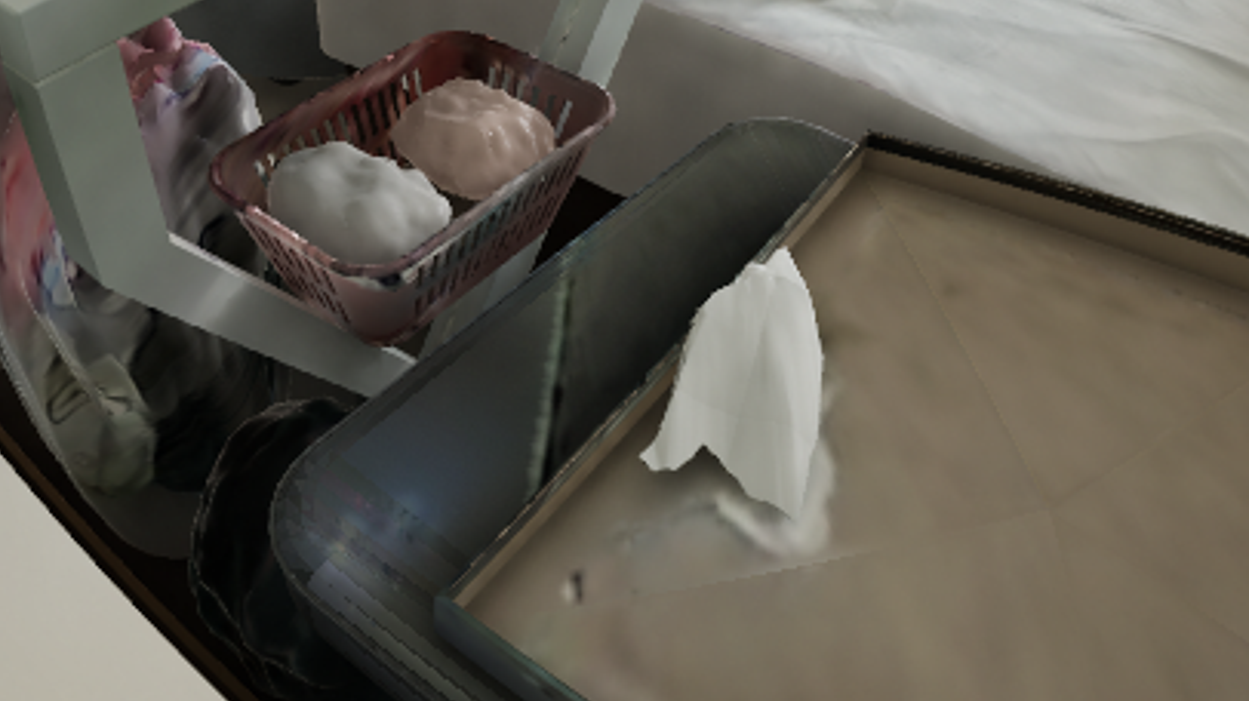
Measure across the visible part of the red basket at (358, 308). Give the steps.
True size: about 13.6 cm
Edge pixels: (357, 74), (504, 263)
Size in pixels = sqrt((504 - 357)^2 + (263 - 74)^2) = 239 px
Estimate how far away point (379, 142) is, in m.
0.58
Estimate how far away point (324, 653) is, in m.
0.61
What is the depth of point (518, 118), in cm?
54.1
